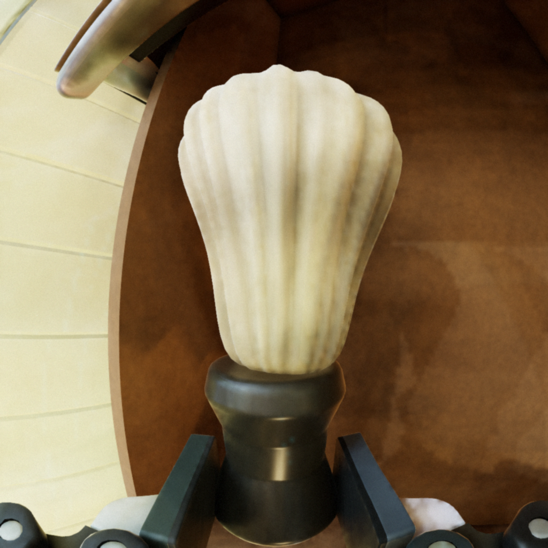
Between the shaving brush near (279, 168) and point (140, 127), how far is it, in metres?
The distance is about 0.067 metres.
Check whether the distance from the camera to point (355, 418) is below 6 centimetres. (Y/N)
N.
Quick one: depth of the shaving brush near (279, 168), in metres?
About 0.037 metres from the camera.
